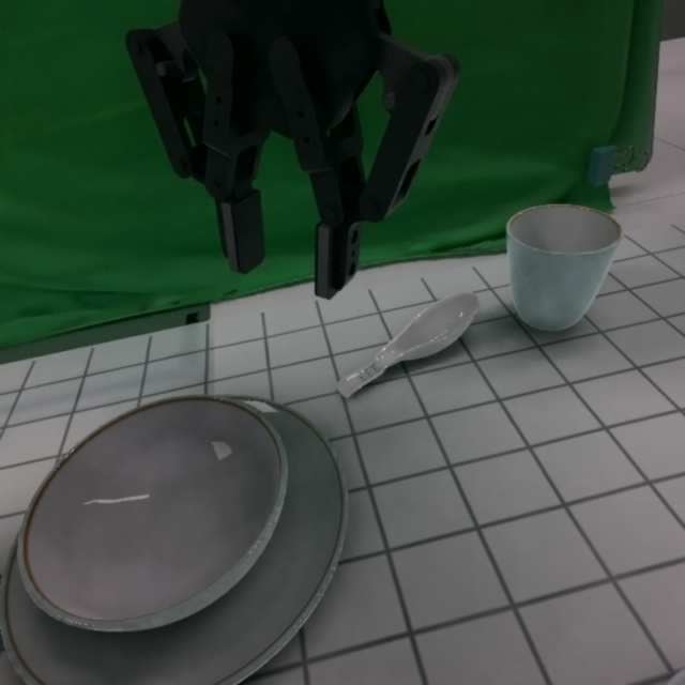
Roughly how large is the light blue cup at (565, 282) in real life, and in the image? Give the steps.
Real size ≈ 8.8 cm
Opposite edges: (565, 204), (565, 328)
Apparent size = 328 - 204 = 124 px
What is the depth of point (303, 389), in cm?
34.9
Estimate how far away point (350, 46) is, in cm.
16.8
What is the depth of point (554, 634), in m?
0.214
